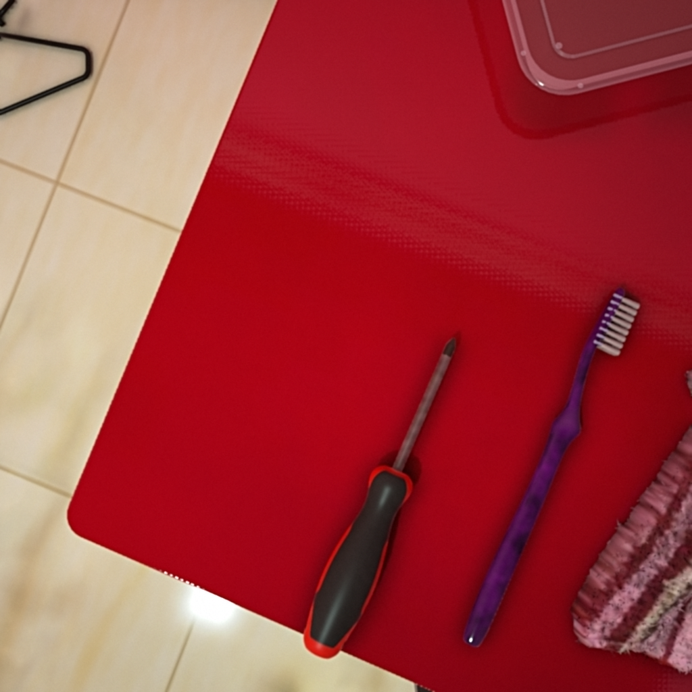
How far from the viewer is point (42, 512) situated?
1.132m

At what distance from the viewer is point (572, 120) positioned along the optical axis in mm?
399

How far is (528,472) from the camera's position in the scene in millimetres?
394

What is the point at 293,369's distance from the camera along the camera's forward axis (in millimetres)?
400

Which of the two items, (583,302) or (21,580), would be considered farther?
(21,580)

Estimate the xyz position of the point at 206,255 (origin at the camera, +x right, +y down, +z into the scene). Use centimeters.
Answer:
(-6.9, -4.4, 40.4)

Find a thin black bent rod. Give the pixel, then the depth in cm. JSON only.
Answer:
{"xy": [63, 86], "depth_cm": 114.5}

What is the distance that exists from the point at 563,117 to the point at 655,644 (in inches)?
9.92

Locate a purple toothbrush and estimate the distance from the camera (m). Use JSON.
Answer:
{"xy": [478, 628], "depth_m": 0.384}

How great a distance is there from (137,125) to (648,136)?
89.3 cm

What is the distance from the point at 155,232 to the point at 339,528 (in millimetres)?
827

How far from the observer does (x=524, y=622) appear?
0.391m

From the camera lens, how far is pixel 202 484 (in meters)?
0.400

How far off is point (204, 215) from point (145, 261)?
0.766 meters

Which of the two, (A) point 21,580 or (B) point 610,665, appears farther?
(A) point 21,580

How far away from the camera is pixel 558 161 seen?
1.309ft

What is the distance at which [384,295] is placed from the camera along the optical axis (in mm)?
400

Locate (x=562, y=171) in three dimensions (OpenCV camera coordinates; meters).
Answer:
(0.105, -0.085, 0.399)

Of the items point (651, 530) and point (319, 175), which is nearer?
point (651, 530)
